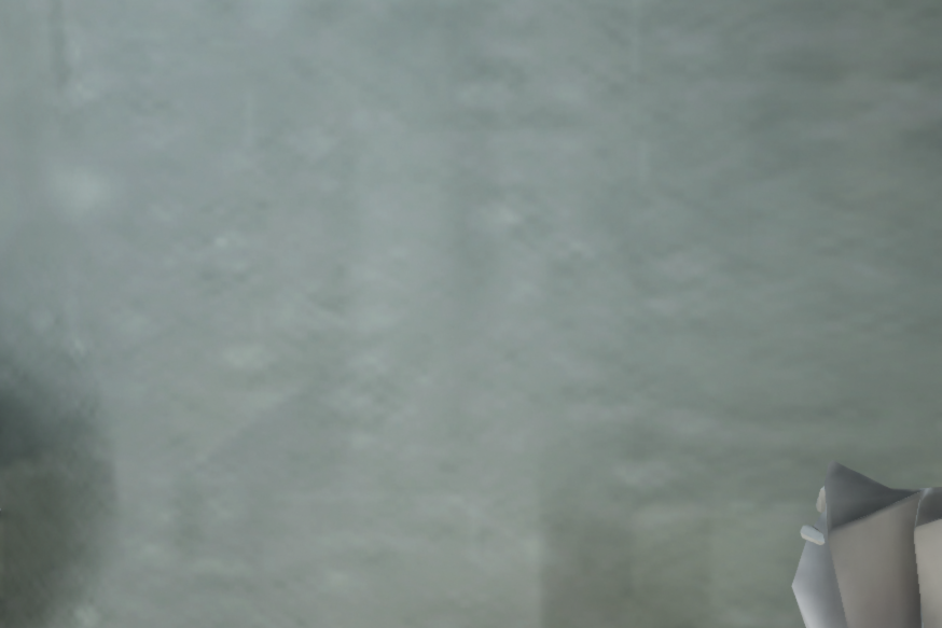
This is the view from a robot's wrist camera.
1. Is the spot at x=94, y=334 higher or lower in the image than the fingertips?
higher
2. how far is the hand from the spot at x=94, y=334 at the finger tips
9.0 cm
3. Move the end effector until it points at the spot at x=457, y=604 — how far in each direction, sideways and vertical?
0.9 cm right and 4.1 cm down
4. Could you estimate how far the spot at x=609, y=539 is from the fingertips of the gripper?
7.2 cm
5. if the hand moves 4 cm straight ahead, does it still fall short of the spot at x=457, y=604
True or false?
true
